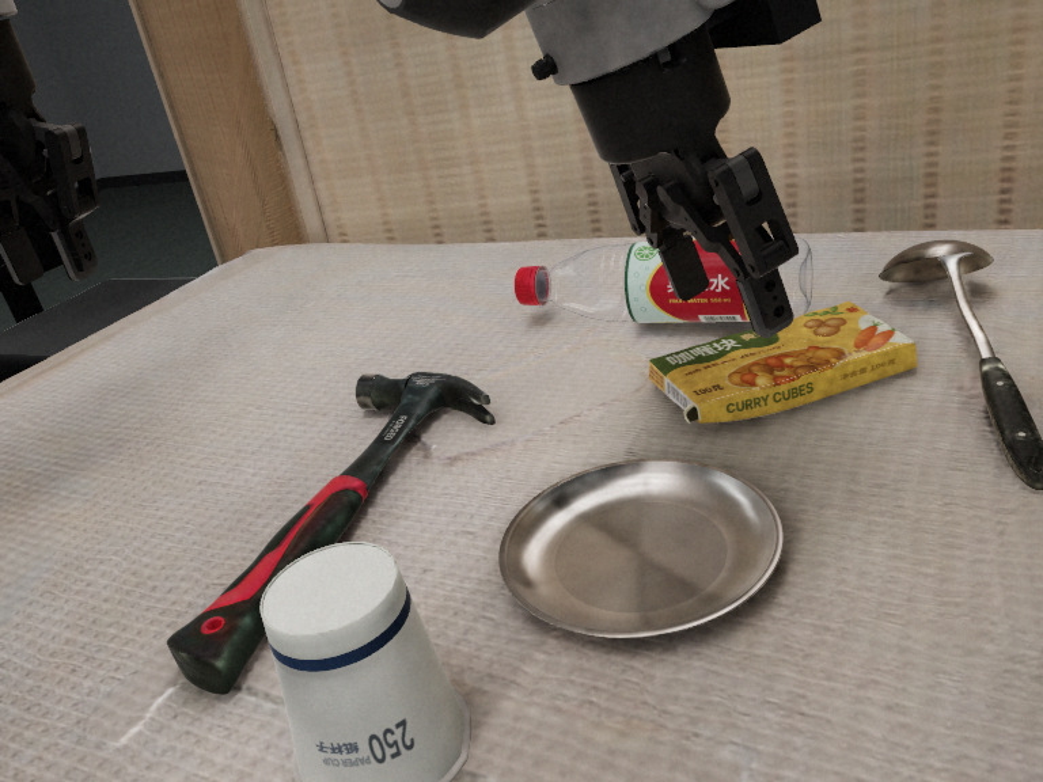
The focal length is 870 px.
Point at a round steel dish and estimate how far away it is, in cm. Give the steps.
Pixel: (676, 530)
Edge pixels: (499, 548), (781, 548)
Apparent size = 781 − 499 = 282 px
Physical size ≈ 13.7 cm
Depth = focal length × physical size / apparent size = 870 × 13.7 / 282 = 42.3 cm
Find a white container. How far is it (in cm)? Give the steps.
Pixel: (367, 619)
Edge pixels: (280, 685), (437, 653)
Apparent size = √((437 − 280)² + (685 − 653)²) = 160 px
Physical size ≈ 6.0 cm
Depth = focal length × physical size / apparent size = 870 × 6.0 / 160 = 32.6 cm
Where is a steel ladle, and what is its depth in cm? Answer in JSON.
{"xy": [1011, 414], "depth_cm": 46.2}
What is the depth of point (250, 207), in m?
1.274
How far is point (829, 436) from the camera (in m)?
0.502
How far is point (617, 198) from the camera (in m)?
0.971
